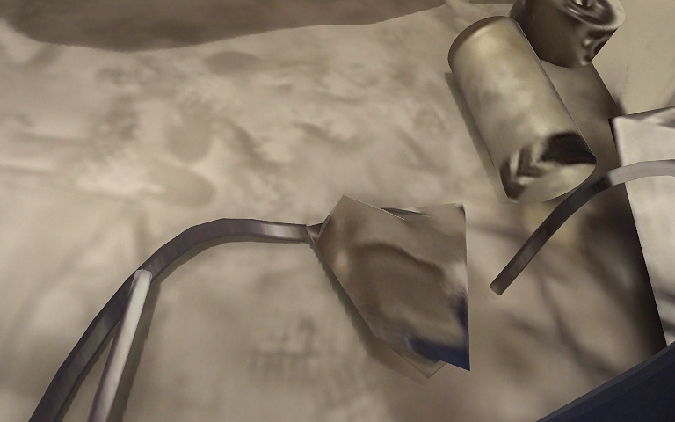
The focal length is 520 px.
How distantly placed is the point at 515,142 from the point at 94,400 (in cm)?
14.7

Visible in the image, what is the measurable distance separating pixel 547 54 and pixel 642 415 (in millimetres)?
218

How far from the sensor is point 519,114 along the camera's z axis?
7.10 inches

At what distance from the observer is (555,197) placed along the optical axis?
19.5 cm

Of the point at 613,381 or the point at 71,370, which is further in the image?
the point at 71,370

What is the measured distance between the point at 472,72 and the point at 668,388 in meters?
0.154

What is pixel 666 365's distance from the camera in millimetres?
71

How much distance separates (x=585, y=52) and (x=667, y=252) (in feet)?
0.434

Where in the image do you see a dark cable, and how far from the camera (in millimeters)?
(92, 342), 124 millimeters

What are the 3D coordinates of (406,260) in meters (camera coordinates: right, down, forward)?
(0.019, 0.013, 0.140)

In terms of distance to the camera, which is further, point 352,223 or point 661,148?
point 661,148

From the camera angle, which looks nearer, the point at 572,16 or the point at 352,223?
the point at 352,223

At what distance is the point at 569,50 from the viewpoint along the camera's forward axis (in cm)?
24.6

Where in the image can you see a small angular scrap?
(422, 315)

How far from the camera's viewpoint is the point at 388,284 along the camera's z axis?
13.5cm

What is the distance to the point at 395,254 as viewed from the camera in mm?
141

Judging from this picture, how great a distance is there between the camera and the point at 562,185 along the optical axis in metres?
0.188

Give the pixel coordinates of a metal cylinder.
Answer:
(496, 52)

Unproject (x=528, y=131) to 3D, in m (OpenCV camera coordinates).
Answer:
(0.065, -0.027, 0.176)

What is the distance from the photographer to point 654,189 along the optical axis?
163mm
